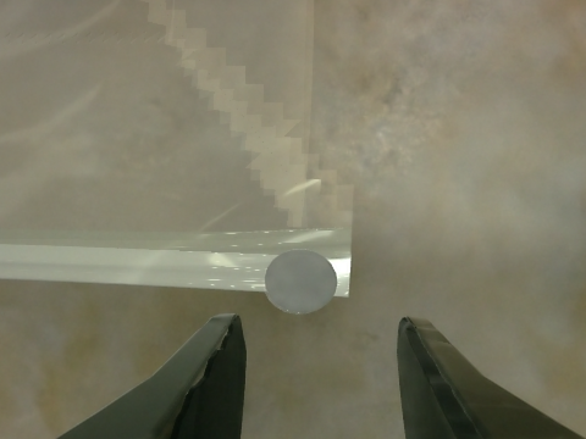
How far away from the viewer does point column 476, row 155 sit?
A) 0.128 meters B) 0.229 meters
B)
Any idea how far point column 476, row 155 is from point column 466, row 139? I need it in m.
0.006 meters
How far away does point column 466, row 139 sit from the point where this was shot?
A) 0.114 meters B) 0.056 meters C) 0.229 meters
C)
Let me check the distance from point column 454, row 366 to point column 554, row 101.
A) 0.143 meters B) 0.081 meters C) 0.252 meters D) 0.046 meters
A)
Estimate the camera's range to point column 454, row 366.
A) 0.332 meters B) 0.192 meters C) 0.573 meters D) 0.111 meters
D)
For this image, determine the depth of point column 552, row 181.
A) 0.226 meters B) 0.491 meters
A)
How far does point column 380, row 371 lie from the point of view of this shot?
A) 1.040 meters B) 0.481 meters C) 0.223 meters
C)
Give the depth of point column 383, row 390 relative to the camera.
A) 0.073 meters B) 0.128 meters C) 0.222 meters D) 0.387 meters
C)
